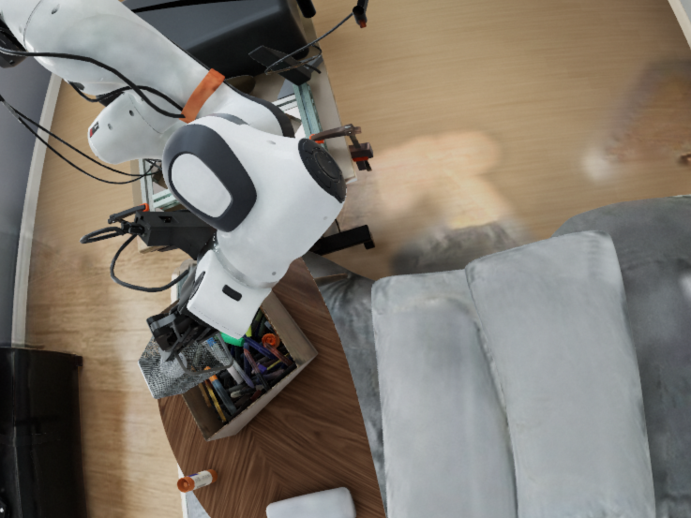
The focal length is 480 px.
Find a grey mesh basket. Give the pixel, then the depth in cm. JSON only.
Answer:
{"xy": [151, 380], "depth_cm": 64.4}

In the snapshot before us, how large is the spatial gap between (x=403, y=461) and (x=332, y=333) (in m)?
0.447

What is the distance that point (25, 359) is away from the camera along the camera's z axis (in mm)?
1648

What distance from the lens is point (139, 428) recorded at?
74.06 inches

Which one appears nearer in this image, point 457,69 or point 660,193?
point 660,193

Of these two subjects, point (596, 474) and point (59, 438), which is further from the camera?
point (59, 438)

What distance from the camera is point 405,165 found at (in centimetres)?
189.2

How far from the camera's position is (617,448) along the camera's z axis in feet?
2.818

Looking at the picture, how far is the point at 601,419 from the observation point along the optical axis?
0.867 meters

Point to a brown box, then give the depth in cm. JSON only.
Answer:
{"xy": [213, 428], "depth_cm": 76.2}

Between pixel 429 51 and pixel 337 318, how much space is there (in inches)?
53.06

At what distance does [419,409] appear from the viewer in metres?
1.067

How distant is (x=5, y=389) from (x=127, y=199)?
1.064 m

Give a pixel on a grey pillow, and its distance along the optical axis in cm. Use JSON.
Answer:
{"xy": [556, 288], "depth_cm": 93.7}

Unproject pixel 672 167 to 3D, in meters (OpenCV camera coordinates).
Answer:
(1.362, -0.396, 1.651)

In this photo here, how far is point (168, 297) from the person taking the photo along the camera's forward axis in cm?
198.7

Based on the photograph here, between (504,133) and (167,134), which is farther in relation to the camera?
(504,133)

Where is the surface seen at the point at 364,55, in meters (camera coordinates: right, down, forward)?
(0.088, -0.930, 2.055)

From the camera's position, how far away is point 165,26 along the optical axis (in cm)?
107.8

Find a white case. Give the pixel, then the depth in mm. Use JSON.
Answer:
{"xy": [320, 516], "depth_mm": 711}

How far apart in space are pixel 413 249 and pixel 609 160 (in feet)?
2.957
